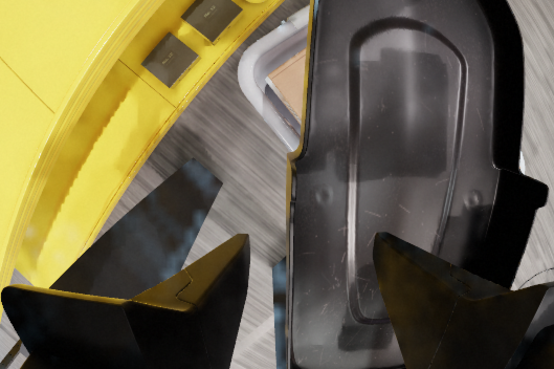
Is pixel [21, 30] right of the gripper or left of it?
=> left
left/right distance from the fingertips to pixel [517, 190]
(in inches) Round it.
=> right: 5 in
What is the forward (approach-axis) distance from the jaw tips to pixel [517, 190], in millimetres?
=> 44 mm
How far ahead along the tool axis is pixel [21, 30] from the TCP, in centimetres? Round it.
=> 20 cm
